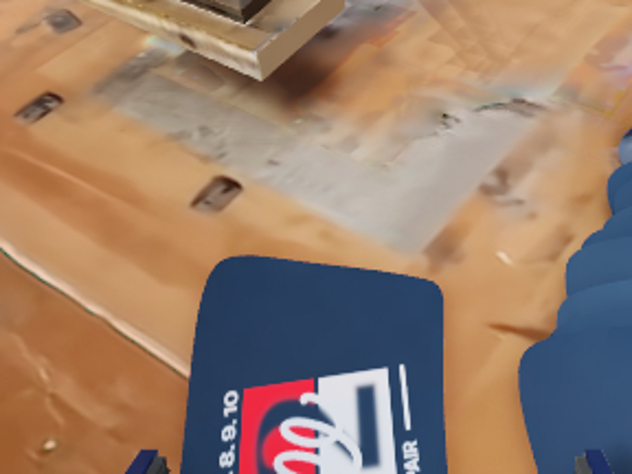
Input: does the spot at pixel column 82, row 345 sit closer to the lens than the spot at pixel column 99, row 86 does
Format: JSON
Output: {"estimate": true}
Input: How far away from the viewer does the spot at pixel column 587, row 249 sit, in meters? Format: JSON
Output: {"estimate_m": 0.256}
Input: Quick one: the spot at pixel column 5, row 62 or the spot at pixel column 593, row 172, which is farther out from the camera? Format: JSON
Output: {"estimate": "spot at pixel column 5, row 62"}
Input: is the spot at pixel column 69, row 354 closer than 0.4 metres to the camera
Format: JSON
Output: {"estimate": true}
